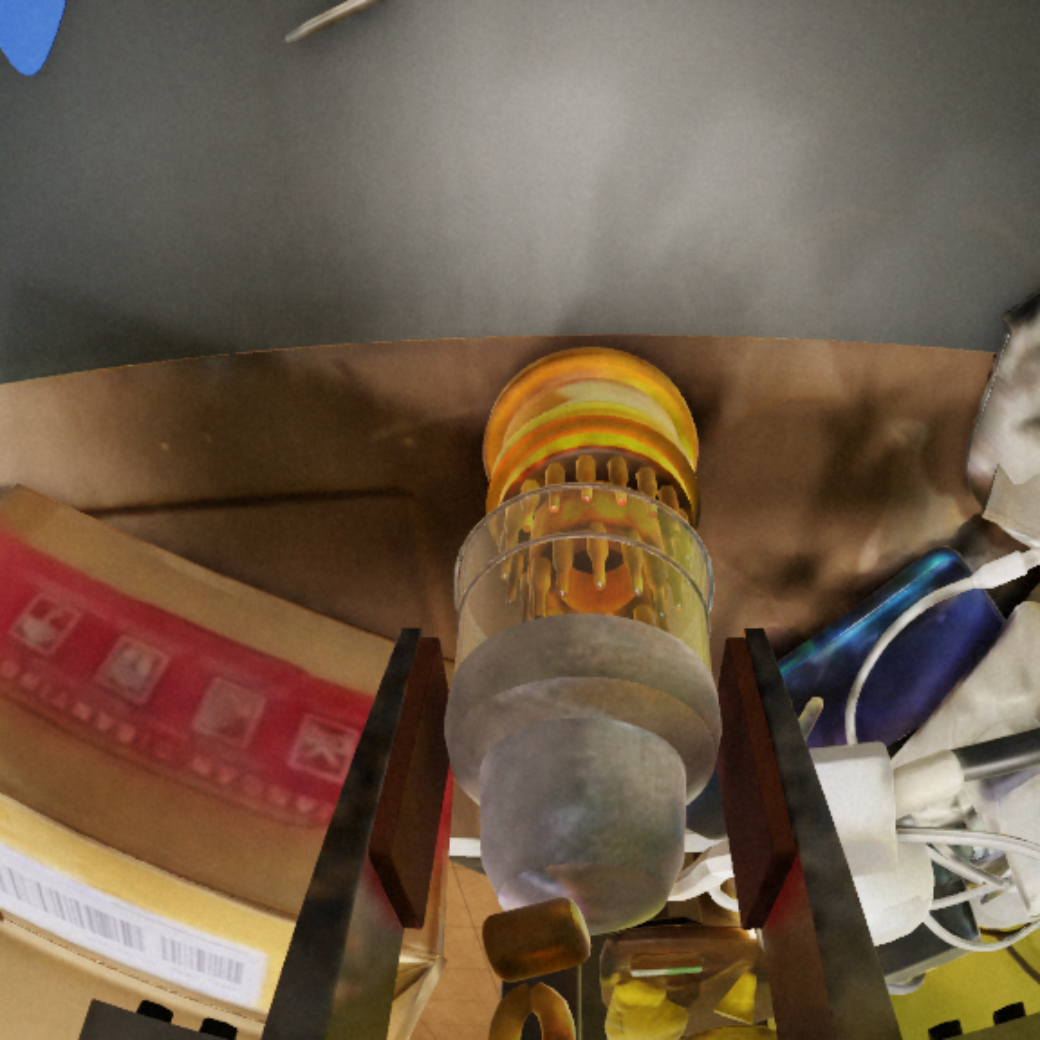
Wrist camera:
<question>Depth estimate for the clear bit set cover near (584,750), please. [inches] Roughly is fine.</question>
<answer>~3 inches</answer>
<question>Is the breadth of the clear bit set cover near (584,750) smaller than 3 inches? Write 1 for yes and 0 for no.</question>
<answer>1</answer>
